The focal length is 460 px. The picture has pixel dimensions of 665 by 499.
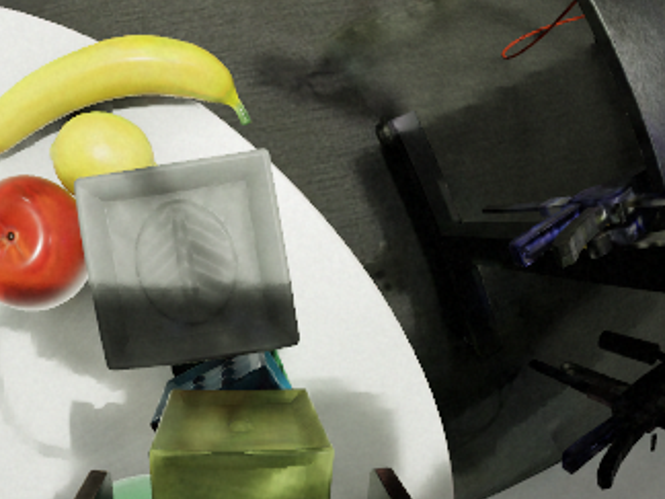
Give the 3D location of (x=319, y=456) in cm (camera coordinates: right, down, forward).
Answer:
(-0.1, 6.2, 12.8)

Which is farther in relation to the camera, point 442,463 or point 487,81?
point 487,81

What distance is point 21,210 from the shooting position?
18.2 centimetres

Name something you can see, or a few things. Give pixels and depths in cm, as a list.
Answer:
- grey block (202, 243): 11.9 cm
- yellow banana (66, 95): 21.5 cm
- red tomato (31, 265): 18.3 cm
- olive block (269, 481): 12.9 cm

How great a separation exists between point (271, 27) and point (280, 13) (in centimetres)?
4.5

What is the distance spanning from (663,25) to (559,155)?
0.971 metres

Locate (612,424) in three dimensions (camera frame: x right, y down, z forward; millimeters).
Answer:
(295, 189, 402)

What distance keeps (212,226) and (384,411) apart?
0.760ft

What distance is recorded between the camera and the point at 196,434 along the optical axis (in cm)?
13.9

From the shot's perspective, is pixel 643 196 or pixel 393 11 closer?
pixel 643 196

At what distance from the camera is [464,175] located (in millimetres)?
1120

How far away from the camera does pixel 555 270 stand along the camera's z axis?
631mm

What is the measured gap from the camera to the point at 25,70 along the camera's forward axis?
237 mm

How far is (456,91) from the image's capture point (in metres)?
1.105

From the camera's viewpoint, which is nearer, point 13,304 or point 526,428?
point 13,304

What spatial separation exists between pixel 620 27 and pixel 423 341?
923mm

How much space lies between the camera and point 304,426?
14.9 cm

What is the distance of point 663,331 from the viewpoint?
1.352 m
